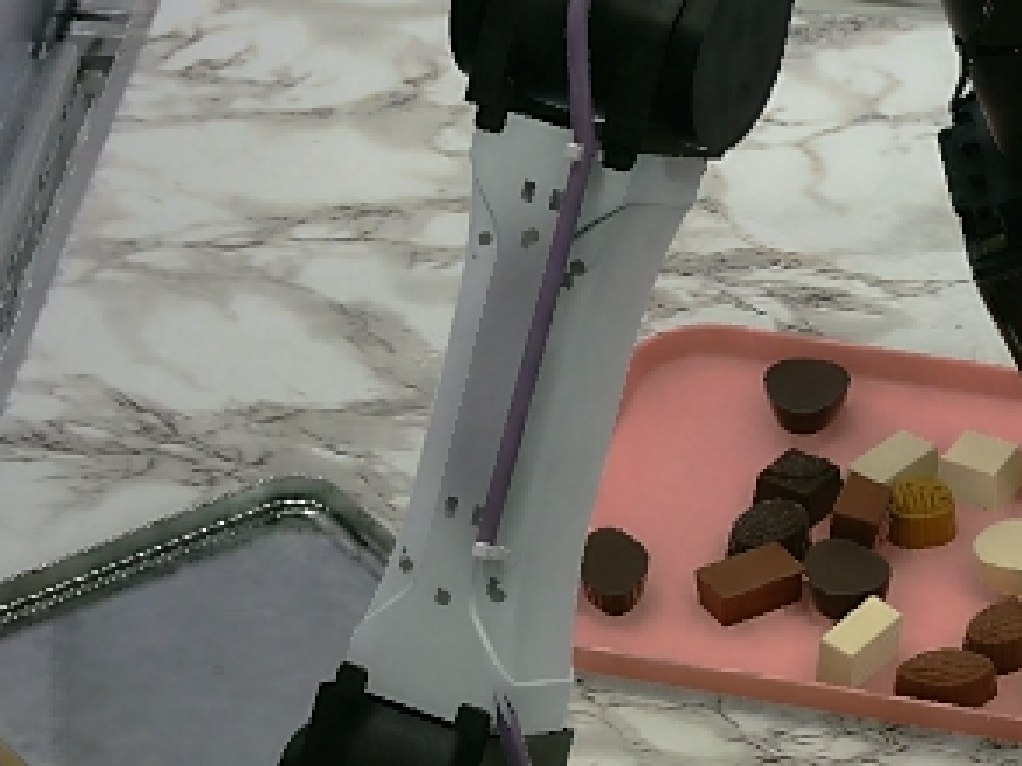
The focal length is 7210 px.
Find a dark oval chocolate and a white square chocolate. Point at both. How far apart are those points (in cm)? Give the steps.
Dark oval chocolate: at (869, 575), depth ~ 265.6 cm
White square chocolate: at (1002, 473), depth ~ 271.7 cm
Offset across the image ~ 6.3 cm
Depth offset = 271.7 - 265.6 = 6.1 cm
Distance = sqrt(offset across the image**2 + depth offset**2) = sqrt(6.3**2 + 6.1**2) = 8.8 cm
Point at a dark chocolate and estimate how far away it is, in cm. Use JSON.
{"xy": [607, 568], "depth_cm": 266.0}
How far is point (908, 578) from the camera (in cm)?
268.1
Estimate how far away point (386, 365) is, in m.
2.801
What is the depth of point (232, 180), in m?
2.910
